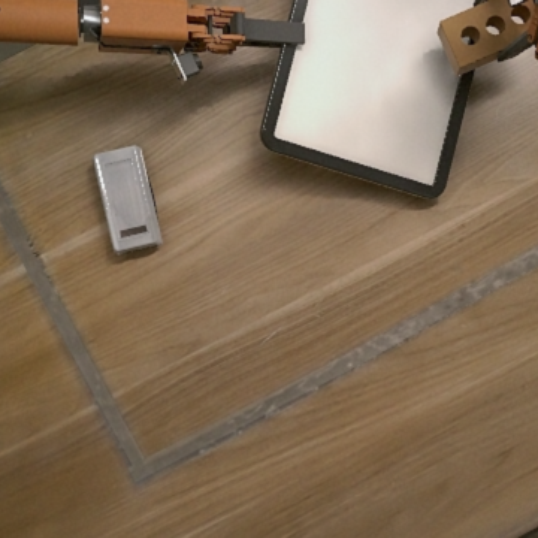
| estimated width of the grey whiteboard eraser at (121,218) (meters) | 0.06 |
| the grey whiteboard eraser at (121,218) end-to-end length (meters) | 0.11 |
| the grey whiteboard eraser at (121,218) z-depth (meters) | 0.96 |
